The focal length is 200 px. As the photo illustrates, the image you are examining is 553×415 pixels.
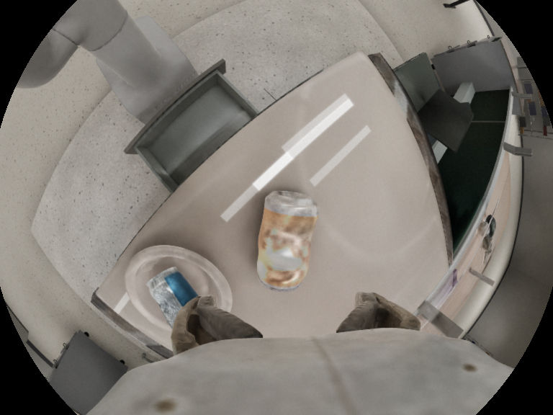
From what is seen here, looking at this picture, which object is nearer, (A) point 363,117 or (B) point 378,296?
(B) point 378,296

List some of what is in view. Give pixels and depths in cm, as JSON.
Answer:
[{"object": "dented can", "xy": [291, 249], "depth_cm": 20.5}]

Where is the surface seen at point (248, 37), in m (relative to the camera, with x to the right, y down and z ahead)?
(-0.170, -1.016, 0.873)

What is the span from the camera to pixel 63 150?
0.734 metres

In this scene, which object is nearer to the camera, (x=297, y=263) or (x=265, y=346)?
(x=265, y=346)

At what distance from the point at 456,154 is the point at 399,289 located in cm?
102.3

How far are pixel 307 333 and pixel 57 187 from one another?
1.699 m

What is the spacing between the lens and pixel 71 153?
76.1 cm

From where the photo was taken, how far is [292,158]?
9.48 inches

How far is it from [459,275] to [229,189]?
1135mm

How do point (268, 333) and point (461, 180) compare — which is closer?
point (268, 333)

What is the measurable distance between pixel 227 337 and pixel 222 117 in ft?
3.059

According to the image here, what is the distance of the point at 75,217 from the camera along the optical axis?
33.84 inches

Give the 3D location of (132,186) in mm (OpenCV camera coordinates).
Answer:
(-840, -124, 937)

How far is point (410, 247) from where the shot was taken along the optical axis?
33.5 centimetres

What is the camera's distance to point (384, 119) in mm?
257

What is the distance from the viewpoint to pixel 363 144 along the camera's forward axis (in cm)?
25.8

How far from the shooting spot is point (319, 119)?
236 mm
